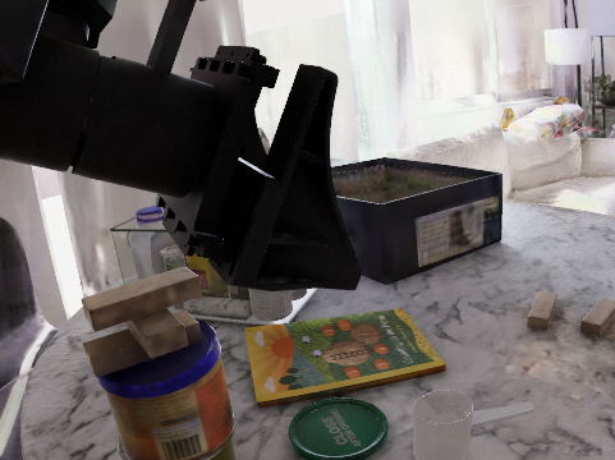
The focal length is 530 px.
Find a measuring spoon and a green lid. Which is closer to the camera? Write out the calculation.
Measuring spoon: at (436, 429), depth ≈ 36.5 cm
Green lid: at (327, 433), depth ≈ 43.6 cm
Comparison: 36.5 < 43.6
Closer to the camera: measuring spoon
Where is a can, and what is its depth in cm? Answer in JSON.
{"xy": [175, 440], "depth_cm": 31.7}
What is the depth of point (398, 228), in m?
0.723
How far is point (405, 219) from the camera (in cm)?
72.7
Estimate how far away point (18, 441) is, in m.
0.918
